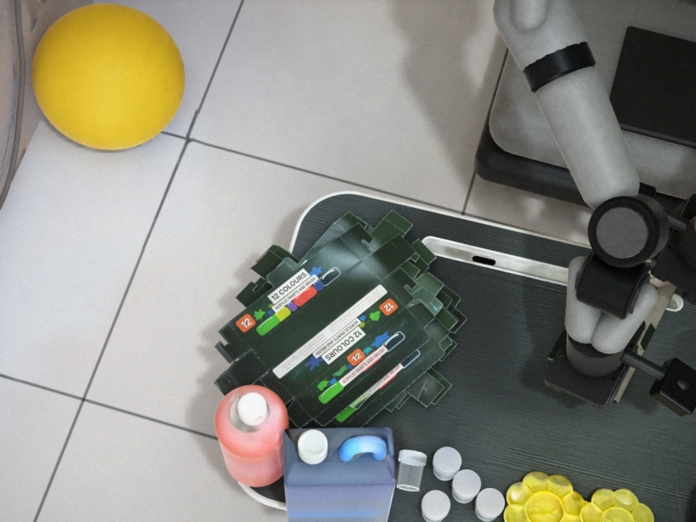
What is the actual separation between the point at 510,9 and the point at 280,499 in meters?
0.560

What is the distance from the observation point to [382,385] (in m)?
1.430

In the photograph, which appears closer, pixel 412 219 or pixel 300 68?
pixel 412 219

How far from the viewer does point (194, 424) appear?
1684 millimetres

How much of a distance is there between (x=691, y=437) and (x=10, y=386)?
33.48 inches

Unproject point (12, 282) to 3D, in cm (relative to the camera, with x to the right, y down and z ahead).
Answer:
(-44.6, 2.8, 176.1)

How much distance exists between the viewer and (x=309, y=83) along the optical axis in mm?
1891

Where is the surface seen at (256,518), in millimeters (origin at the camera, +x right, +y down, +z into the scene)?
(-113, 318, 1635)

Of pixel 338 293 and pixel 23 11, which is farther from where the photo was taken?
pixel 23 11

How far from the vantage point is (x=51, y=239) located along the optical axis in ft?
5.865

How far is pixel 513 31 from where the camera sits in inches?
47.01

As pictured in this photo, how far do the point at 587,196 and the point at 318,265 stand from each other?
38.4 cm

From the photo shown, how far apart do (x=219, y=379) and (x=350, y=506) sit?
0.225 meters

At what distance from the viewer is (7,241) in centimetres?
178.6

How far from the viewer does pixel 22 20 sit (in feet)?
5.606

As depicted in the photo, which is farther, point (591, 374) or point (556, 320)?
point (556, 320)

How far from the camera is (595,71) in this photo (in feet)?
3.914
